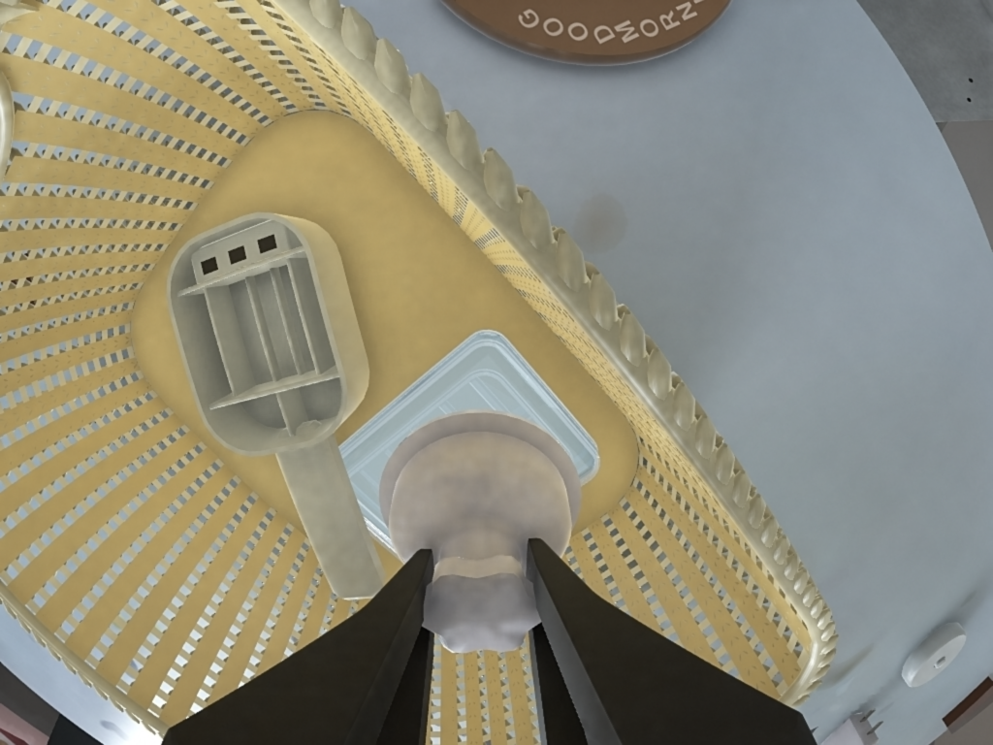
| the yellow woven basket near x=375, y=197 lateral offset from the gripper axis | Left by 3 centimetres. |
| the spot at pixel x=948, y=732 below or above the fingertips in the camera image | Below. |
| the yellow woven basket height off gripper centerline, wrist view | Up by 8 centimetres. |
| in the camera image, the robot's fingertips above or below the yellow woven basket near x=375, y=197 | Below. |
